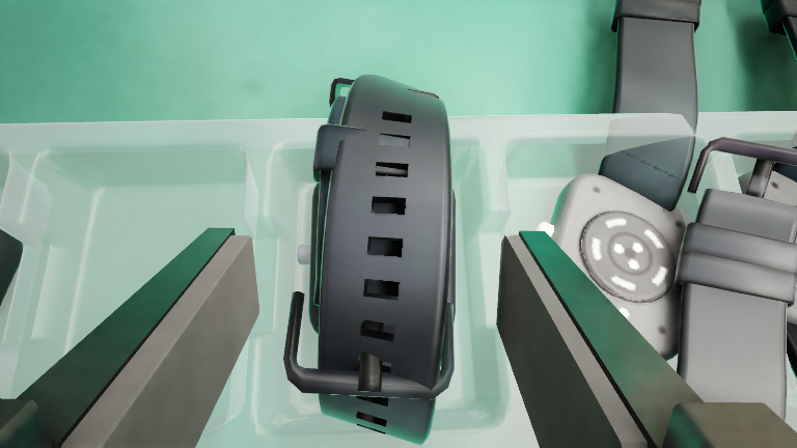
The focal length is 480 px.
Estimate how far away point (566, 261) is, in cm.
6.6
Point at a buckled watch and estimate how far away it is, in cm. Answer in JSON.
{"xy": [396, 272], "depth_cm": 7.3}
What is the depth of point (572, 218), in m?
0.12
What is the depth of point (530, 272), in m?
0.06
